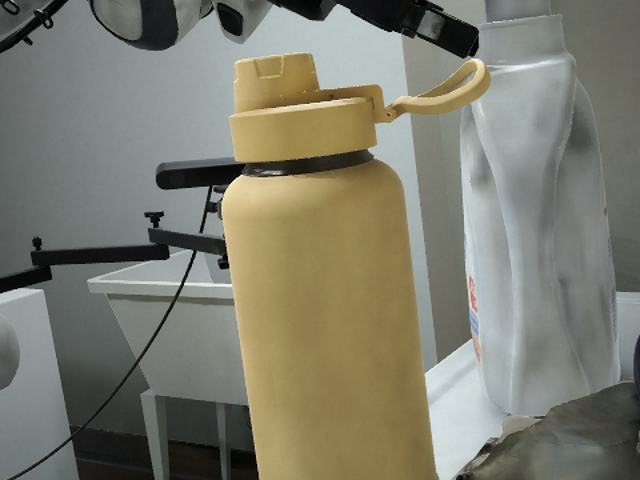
I want to know how far the white detergent bottle at pixel 564,294 is from the camera. Give it in m. Number only.
0.624
What's the distance from my viewpoint to point 379,368, in m? Number only.
0.431
Estimate depth: point 510,191. Give it in m. Number only.
0.596
distance from camera to point 87,248, in m? Number only.
1.479
Next, the distance between point 371,420 and the white detergent bottle at pixel 564,294. Give it in m. Number only.
0.243
How far does point 523,119 lie from the point of view of this shot, in m? Number only.
0.601
